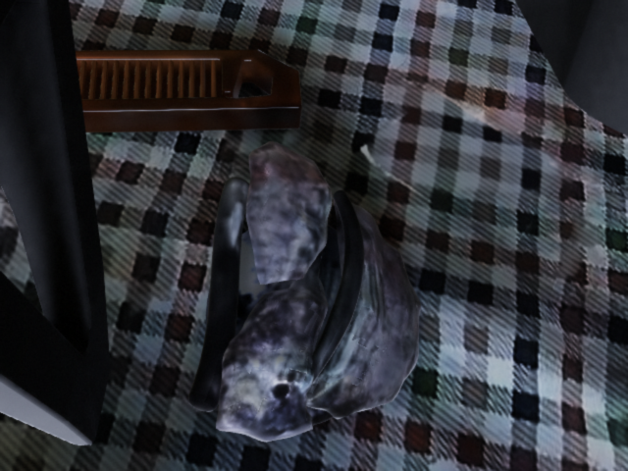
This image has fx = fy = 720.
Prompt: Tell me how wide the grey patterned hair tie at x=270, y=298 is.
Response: Around 0.054 metres

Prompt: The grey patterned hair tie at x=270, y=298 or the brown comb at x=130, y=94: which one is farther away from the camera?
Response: The brown comb

